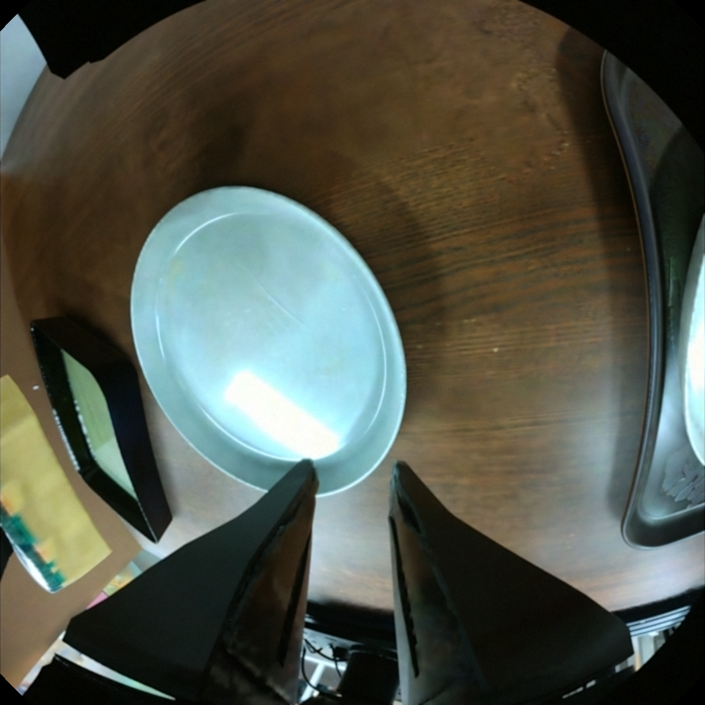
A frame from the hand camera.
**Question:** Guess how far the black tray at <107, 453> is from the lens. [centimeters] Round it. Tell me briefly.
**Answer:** Maybe 34 centimetres.

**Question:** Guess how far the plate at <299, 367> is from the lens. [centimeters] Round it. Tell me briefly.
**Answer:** Maybe 18 centimetres.

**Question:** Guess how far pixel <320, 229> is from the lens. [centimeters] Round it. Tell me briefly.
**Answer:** Maybe 14 centimetres.

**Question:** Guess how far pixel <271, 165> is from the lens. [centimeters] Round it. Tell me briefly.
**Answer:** Maybe 14 centimetres.

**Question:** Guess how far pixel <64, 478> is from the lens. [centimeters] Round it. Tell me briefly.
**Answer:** Maybe 7 centimetres.

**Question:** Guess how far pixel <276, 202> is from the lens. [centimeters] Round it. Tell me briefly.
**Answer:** Maybe 13 centimetres.

